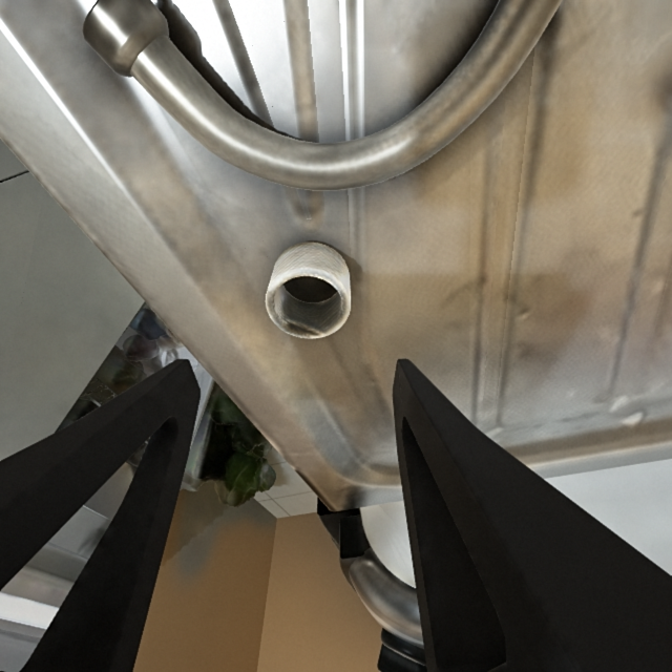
- the curved metal spout pipe near (453, 106) range from camera: 85 mm
- farther object (point (23, 167) | the small white ring near (321, 322)): point (23, 167)
- depth of point (33, 349): 667 mm
- point (207, 197) distance from viewpoint: 115 mm
